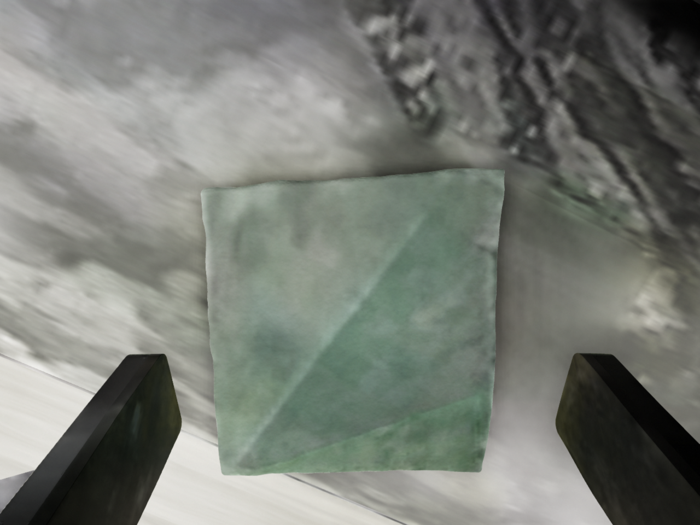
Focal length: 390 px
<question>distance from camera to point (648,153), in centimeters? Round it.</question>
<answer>11 cm</answer>
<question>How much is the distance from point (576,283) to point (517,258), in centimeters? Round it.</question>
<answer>2 cm</answer>
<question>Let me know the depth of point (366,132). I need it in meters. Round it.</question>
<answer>0.10 m</answer>
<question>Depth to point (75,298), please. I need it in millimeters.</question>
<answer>112 mm</answer>
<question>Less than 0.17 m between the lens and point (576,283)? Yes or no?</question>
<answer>yes</answer>
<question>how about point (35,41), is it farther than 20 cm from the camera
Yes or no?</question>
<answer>no</answer>
